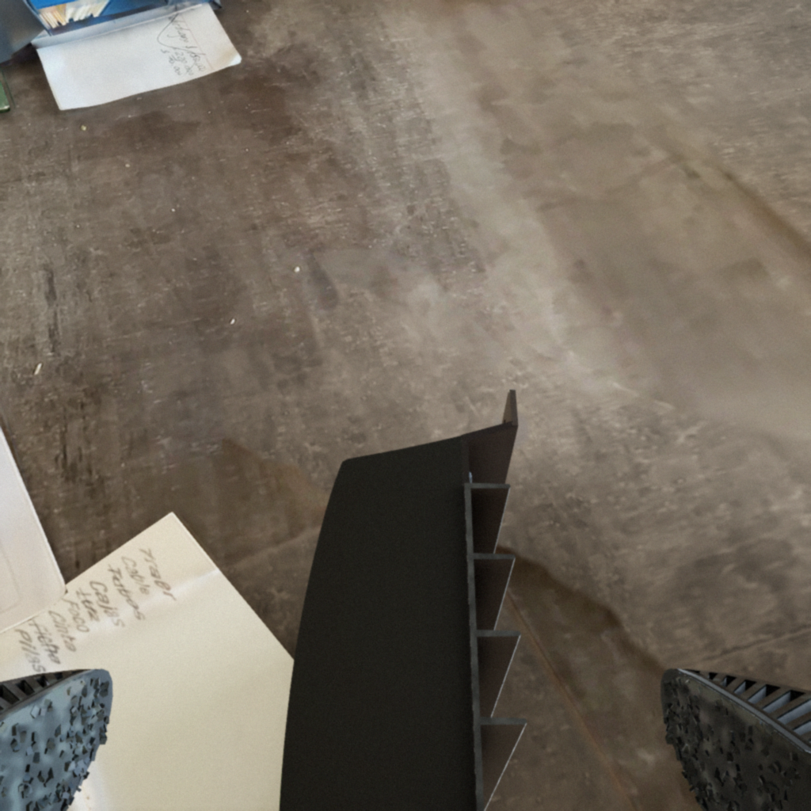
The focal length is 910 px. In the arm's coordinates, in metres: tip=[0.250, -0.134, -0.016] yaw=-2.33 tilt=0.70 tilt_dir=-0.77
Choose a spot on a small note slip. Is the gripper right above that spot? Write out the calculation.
Small note slip: at (110, 53)
Spot straight below the gripper: (391, 721)
Gap right in the picture ~ -0.156 m
Gap up in the picture ~ 0.385 m
Picture right, in the arm's axes = (cos(yaw), sin(yaw)) = (cos(-2.33), sin(-2.33)) = (-0.688, -0.725)
Picture up, in the arm's axes = (-sin(yaw), cos(yaw)) = (0.725, -0.688)
Move = gap right * picture right + gap up * picture up = -0.156 * (-0.688, -0.725) + 0.385 * (0.725, -0.688) = (0.386, -0.152) m
Target = tip + move = (0.250, -0.134) + (0.386, -0.152) = (0.636, -0.286) m
Length of the move = sqrt(0.386**2 + (-0.152)**2) = 0.415 m
Lined up (within 0.02 m)? 0.415 >= 0.02, so no
